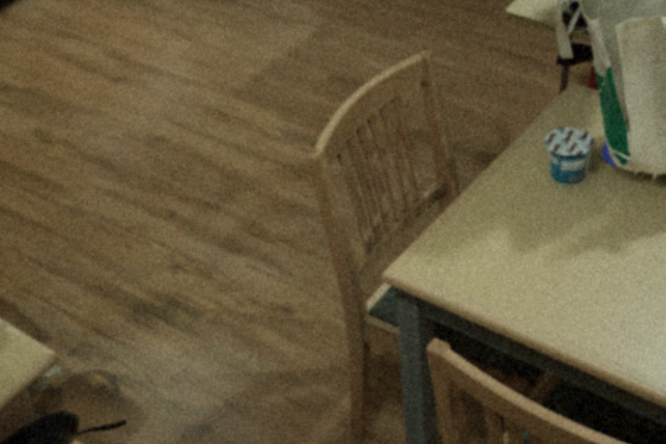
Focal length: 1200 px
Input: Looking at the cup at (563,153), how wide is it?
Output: Approximately 0.08 metres
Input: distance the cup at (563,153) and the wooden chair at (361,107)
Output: Approximately 0.45 metres
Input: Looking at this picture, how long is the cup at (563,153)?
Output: Approximately 0.11 metres
